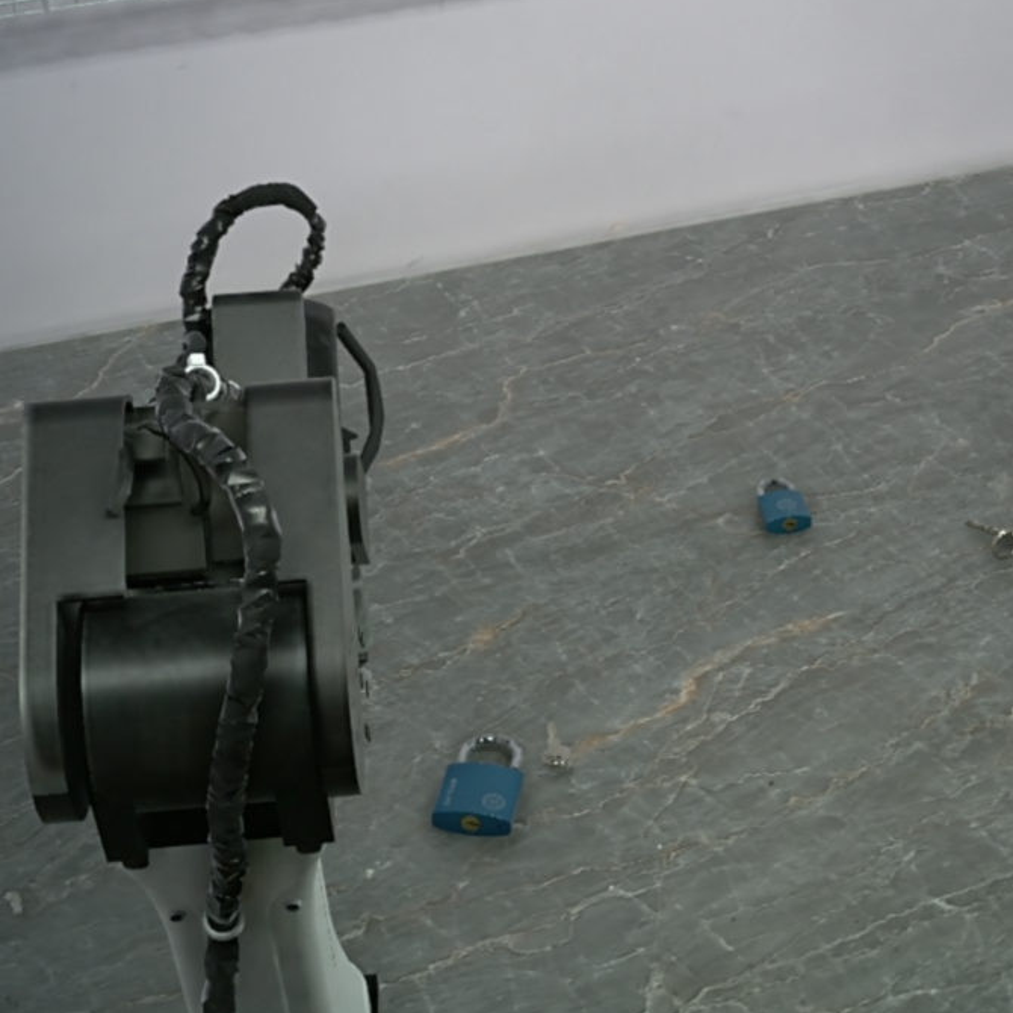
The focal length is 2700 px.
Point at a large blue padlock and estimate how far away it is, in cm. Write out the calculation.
Location: (466, 799)
Edge pixels: (444, 774), (521, 796)
Apparent size = sqrt((521 - 444)^2 + (796 - 774)^2) = 80 px
Physical size ≈ 3.9 cm
Distance from the camera = focal length * physical size / apparent size = 2700 * 3.9 / 80 = 131.6 cm
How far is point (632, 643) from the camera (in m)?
1.378
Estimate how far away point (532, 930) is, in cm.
121.1
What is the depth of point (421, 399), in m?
1.567
